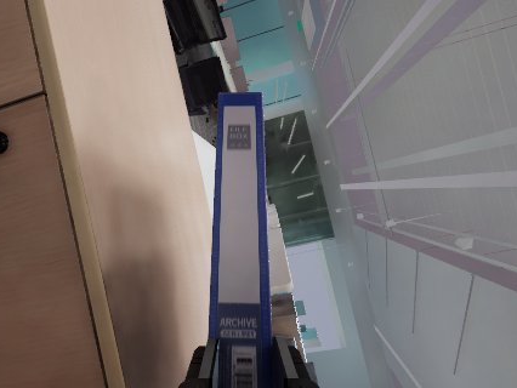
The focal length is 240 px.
How do I reposition the tool tip sideways and up or down so it's aimed at the point at x=50, y=214? (in inches)
7.3 inches to the left and 3.1 inches up, then it's aligned.

Left or right of the claw is the point at x=4, y=246?
Pretty sure it's left.

What move in the plane at right angles to the fingers makes the tool tip face the point at x=3, y=64 head-on? (in inches)
I'd say 9.3 inches to the left and 8.9 inches up.

Along the gripper's forward direction, how far do the fingertips have left to the point at x=50, y=214? (in inches)
Roughly 3.4 inches ahead of the tips.

How far must the end effector move forward until its tips are level with the point at x=3, y=64? (in inches)
3.5 inches.

